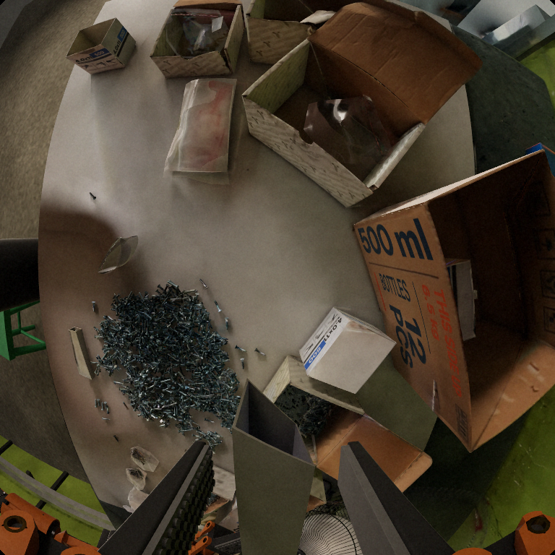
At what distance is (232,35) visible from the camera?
294 millimetres

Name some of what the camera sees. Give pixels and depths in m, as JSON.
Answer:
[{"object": "white box", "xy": [347, 345], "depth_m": 0.335}, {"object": "open cardboard box", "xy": [445, 61], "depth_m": 0.232}, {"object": "empty plastic bag", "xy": [341, 131], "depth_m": 0.326}]

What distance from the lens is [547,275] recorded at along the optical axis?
8.78 inches

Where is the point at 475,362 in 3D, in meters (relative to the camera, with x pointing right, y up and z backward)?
(0.309, -0.133, -0.325)

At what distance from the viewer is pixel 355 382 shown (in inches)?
13.42

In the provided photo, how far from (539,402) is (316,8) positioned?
1105 mm

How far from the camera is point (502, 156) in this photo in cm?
38.6

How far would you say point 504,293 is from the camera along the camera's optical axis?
13.14 inches

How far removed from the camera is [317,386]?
1.184 ft

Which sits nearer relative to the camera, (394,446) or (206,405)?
(394,446)

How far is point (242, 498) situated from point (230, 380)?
1.154 ft

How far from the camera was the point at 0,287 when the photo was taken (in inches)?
12.39

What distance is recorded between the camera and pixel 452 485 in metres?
0.498

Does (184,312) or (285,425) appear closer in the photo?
(285,425)

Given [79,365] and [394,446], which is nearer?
[394,446]

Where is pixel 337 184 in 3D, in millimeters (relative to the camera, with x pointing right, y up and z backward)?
(79, 122, -332)

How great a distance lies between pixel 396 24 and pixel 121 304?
1.968 feet

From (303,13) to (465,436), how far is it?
685 millimetres
